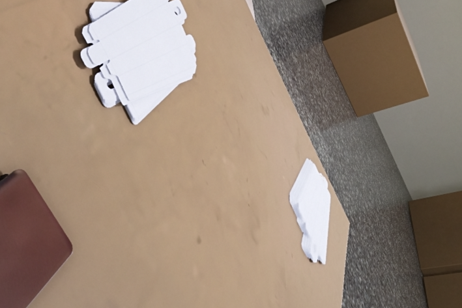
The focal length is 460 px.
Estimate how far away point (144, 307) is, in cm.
45.1
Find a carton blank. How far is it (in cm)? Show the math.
Location: (139, 23)
Endpoints: (120, 5), (169, 84)
Size in pixels = √((169 − 120)² + (84 − 5)²) = 93 px
Real size ≈ 11.6 cm
Distance from the camera = focal length × real size / size in pixels = 460 × 11.6 / 93 = 57.4 cm
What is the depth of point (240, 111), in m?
0.799
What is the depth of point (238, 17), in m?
0.932
